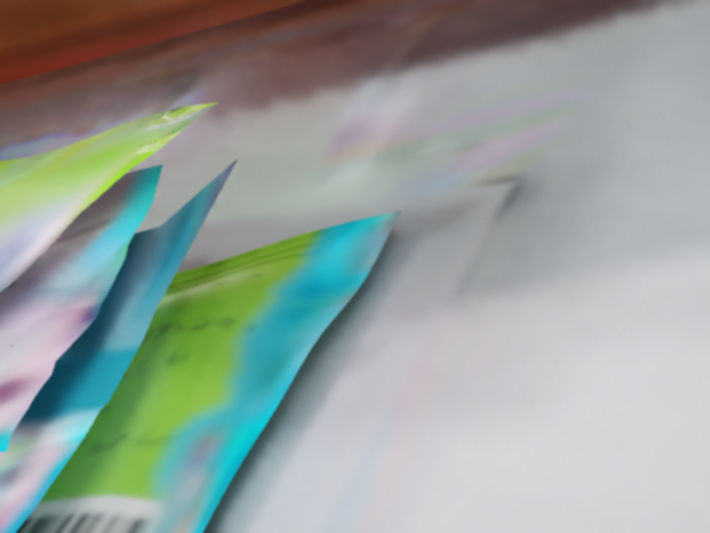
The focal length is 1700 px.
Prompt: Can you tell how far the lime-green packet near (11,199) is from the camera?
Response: 0.284 m

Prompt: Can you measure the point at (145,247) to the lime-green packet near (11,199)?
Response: 0.029 m

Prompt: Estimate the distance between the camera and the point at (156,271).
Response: 0.289 m

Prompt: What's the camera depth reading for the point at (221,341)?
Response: 0.298 m

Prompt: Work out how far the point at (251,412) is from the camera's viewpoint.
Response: 0.285 m

